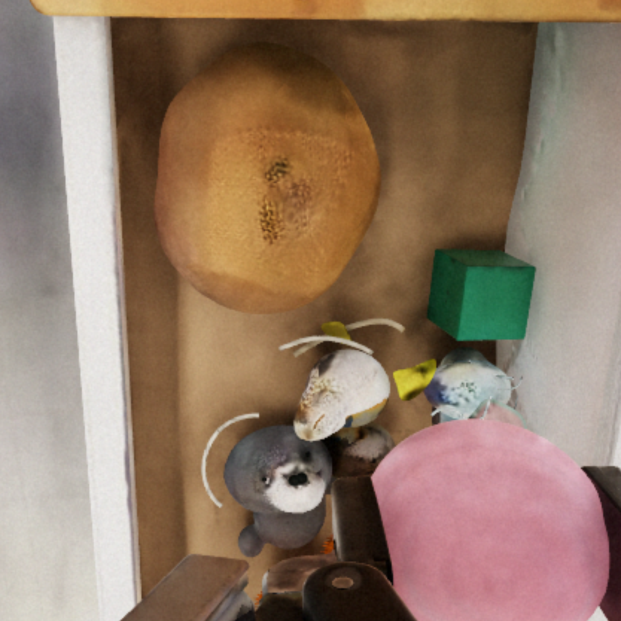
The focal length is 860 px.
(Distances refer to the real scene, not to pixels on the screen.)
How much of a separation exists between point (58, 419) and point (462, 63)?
64.2 cm

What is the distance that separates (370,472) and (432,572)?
18.8 centimetres

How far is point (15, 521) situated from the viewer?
2.876 feet

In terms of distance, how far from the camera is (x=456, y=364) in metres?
0.332

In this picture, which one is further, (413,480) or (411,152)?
(411,152)

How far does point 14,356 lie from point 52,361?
0.036 m

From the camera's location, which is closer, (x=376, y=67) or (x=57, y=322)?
(x=376, y=67)

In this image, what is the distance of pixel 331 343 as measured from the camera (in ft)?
1.121

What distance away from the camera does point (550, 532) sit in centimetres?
13.9

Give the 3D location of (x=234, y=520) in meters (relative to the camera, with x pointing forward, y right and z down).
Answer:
(0.359, -0.032, 0.088)

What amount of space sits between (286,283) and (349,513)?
12.6cm

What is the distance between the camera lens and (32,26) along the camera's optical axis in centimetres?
71.9

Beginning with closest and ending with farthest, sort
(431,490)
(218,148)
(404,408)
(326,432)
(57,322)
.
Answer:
(431,490), (218,148), (326,432), (404,408), (57,322)

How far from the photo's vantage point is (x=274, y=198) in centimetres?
24.4

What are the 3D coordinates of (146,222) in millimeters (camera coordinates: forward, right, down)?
(307, -58, -31)

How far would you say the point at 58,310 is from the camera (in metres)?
0.808

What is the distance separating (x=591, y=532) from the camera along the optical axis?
0.468 ft
